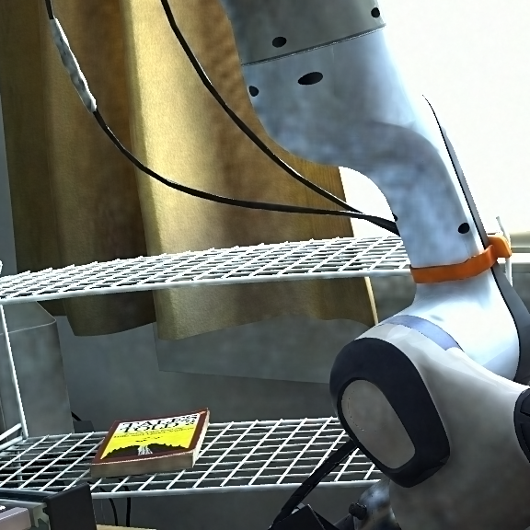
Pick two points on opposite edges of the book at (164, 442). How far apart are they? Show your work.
Actual size: about 11.1 cm
Opposite edges: (96, 452), (204, 437)
Size in the image = sqrt((204 - 96)^2 + (452 - 437)^2) = 109 px
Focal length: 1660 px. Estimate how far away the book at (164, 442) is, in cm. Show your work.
Distance = focal length * actual size / size in the image = 1660 * 11.1 / 109 = 169.0 cm
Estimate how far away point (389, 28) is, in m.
1.156
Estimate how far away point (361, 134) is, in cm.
115.0
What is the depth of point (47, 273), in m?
1.777
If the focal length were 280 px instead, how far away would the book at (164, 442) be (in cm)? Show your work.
Distance = focal length * actual size / size in the image = 280 * 11.1 / 109 = 28.5 cm
